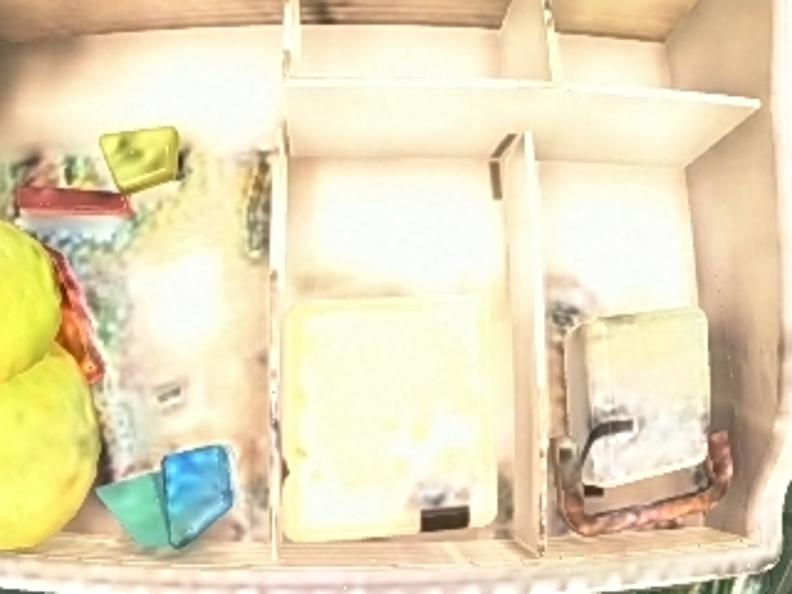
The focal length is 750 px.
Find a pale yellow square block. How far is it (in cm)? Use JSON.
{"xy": [365, 464], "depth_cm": 15.8}
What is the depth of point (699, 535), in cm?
16.2
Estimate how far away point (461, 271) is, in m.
0.183
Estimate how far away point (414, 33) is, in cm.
19.2
